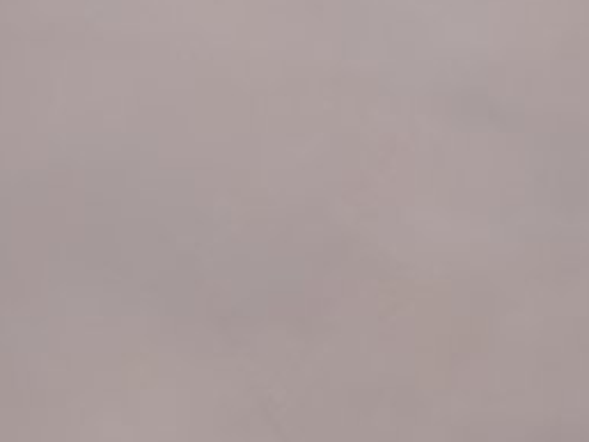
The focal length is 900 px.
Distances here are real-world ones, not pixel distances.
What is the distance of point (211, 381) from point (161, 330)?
12mm

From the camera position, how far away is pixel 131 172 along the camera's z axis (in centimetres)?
16.1

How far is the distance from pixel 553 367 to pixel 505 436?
0.02m

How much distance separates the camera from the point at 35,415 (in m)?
0.17

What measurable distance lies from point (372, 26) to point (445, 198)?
30 mm

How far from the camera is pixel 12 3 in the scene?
0.523 feet

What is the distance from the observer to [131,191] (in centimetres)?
16.1

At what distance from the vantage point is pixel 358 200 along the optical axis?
15.6 cm

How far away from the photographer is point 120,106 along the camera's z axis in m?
0.16

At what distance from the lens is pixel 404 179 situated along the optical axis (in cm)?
15.4

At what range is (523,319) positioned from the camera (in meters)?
0.15

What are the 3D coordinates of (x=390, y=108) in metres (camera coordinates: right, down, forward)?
(0.016, -0.018, 0.153)

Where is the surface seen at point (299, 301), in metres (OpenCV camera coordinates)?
(0.001, 0.014, 0.160)

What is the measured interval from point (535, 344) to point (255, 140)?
0.193ft

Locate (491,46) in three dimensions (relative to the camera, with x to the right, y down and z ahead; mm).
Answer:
(32, -29, 149)

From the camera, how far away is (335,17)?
0.15m
